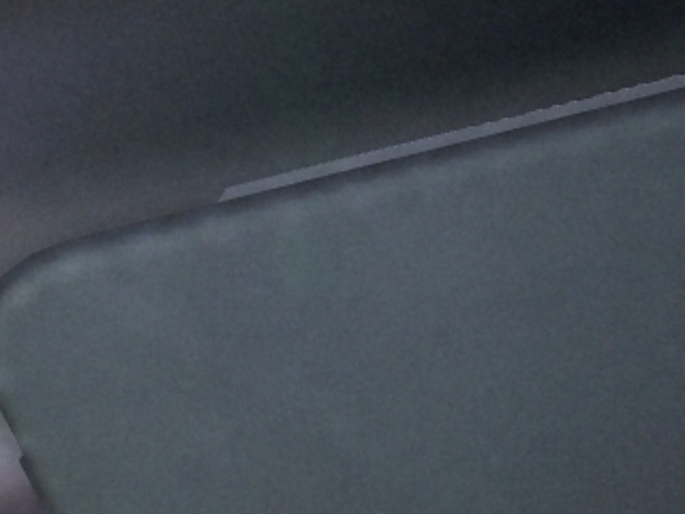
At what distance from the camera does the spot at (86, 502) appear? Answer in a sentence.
The spot at (86, 502) appears at a camera distance of 38.0 cm.
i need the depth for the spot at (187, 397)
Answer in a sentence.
Along the camera's viewing axis, the spot at (187, 397) is 36.1 cm out.
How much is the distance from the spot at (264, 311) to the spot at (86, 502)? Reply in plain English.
Straight-line distance, the spot at (264, 311) to the spot at (86, 502): 7.5 cm.
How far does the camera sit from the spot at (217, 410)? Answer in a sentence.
From the lens, the spot at (217, 410) is about 36.5 cm away.
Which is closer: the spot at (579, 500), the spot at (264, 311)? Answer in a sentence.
Between the spot at (579, 500) and the spot at (264, 311), the one closer to the camera is the spot at (264, 311).
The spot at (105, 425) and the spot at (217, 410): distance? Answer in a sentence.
The segment joining the spot at (105, 425) and the spot at (217, 410) has a length of 2.6 cm.
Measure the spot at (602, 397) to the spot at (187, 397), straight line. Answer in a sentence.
The distance from the spot at (602, 397) to the spot at (187, 397) is 10.2 cm.
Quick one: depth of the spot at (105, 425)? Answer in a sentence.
The camera sees the spot at (105, 425) at a depth of 36.3 cm.
